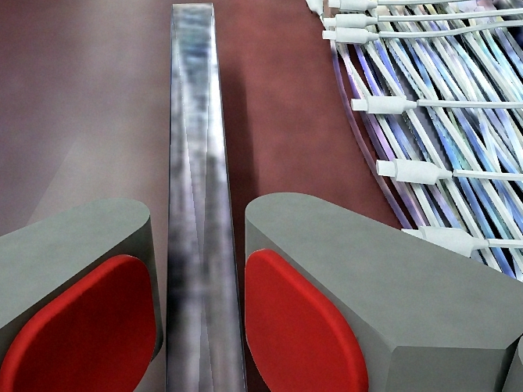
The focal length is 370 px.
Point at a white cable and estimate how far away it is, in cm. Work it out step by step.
Location: (423, 168)
Endpoints: (376, 167), (451, 175)
Size in pixels = √((451 − 376)² + (175 − 167)²) = 75 px
Actual size ≈ 2.6 cm
Depth = focal length × actual size ÷ size in pixels = 370 × 2.6 ÷ 75 = 12.8 cm
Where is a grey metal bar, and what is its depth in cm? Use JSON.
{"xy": [192, 238], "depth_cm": 10.0}
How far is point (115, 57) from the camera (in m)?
0.191
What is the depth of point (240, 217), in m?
0.142
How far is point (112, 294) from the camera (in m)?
0.066
